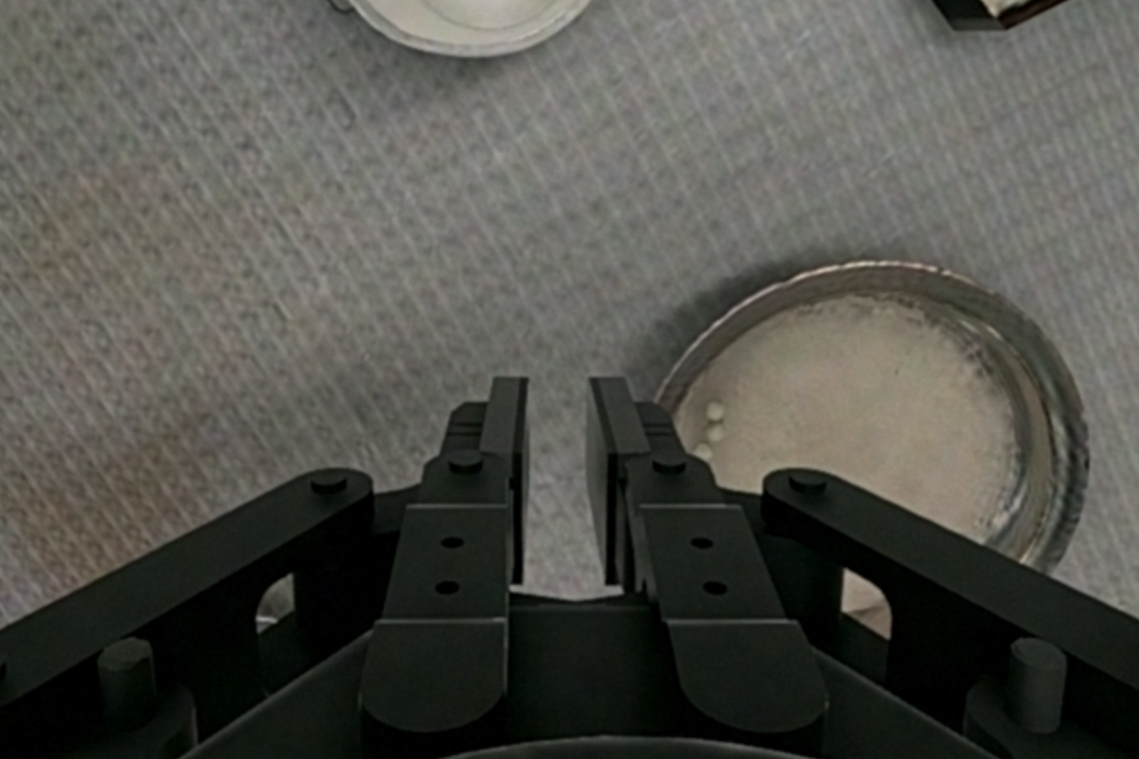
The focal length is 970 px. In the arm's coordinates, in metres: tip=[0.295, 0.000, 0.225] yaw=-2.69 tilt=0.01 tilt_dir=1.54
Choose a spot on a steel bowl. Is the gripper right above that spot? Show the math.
Steel bowl: at (1038, 496)
Spot straight below the gripper: (547, 259)
Gap right in the image ≈ 0.150 m
Gap up in the image ≈ -0.067 m
Image right, in the arm's axes = (cos(yaw), sin(yaw)) = (cos(-2.69), sin(-2.69)) = (-0.900, -0.436)
Image up, in the arm's axes = (-sin(yaw), cos(yaw)) = (0.436, -0.900)
Move = gap right × image right + gap up × image up = 0.150 × (-0.900, -0.436) + (-0.067) × (0.436, -0.900) = (-0.164, -0.005) m
Goal = tip + move = (0.295, 0.000) + (-0.164, -0.005) = (0.131, -0.005) m
Distance to move = √((-0.164)² + (-0.005)²) = 0.164 m
Lined up (within 0.02 m)? 0.164 ≥ 0.02, so no
